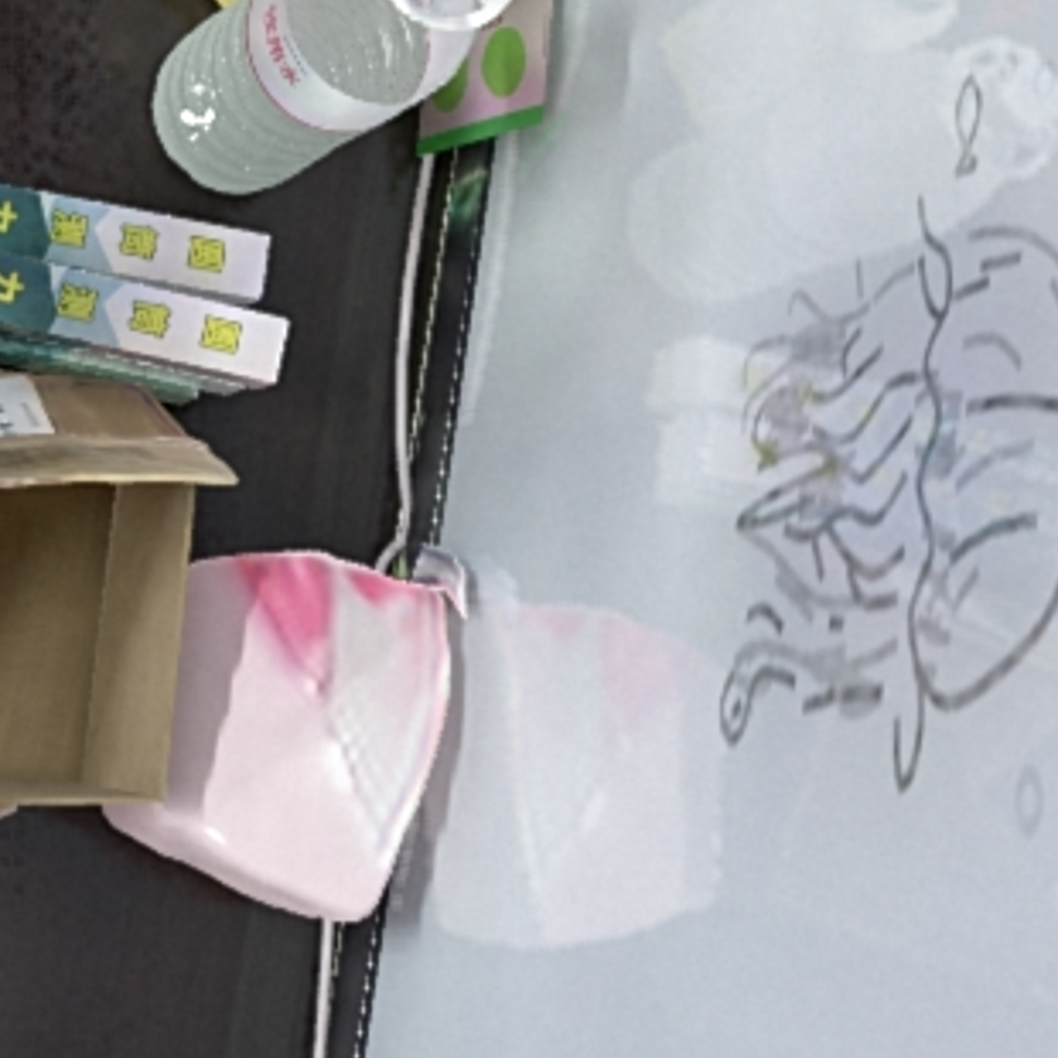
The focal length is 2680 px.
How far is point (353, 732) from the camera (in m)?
1.167
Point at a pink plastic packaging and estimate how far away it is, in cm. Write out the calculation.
Position in the image: (295, 646)
Opposite edges: (231, 886), (348, 563)
Size in the image = sqrt((348 - 231)**2 + (886 - 563)**2) = 344 px
Real size ~ 15.3 cm
Distance from the camera = focal length * real size / size in the image = 2680 * 15.3 / 344 = 119.2 cm
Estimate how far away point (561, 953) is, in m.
1.052
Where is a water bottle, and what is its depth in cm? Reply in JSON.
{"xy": [377, 39], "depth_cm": 106.8}
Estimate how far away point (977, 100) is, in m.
0.892
